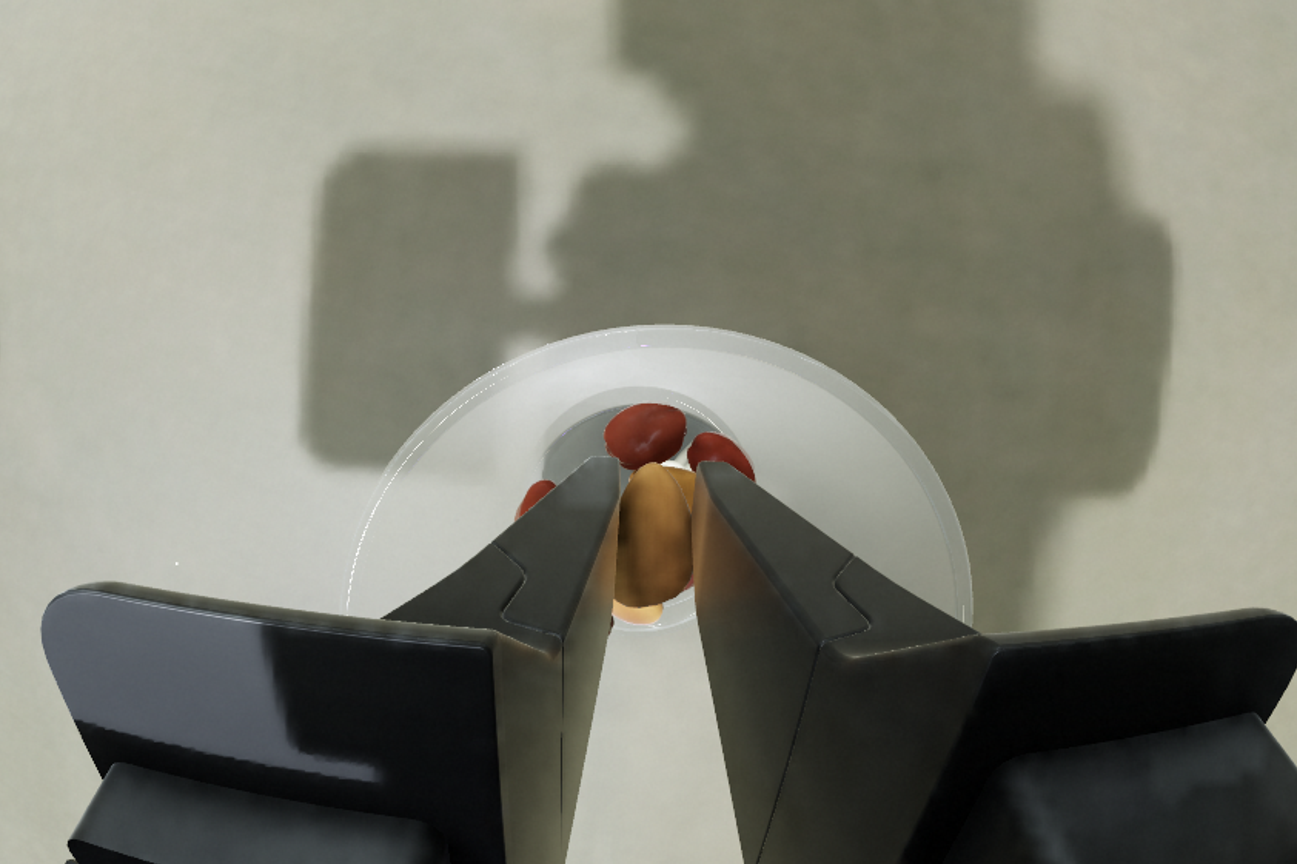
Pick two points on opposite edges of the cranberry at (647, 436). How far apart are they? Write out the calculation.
Real size: about 1.5 cm
Opposite edges: (603, 436), (683, 436)
Size in the image = 683 - 603 = 80 px
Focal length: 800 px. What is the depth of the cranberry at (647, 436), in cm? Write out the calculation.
Distance from the camera = focal length * real size / size in the image = 800 * 1.5 / 80 = 15.0 cm
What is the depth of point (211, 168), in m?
0.164
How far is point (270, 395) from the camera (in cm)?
16.7
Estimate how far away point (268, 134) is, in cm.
16.3
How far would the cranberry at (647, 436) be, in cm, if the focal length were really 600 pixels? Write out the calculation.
Distance from the camera = focal length * real size / size in the image = 600 * 1.5 / 80 = 11.2 cm
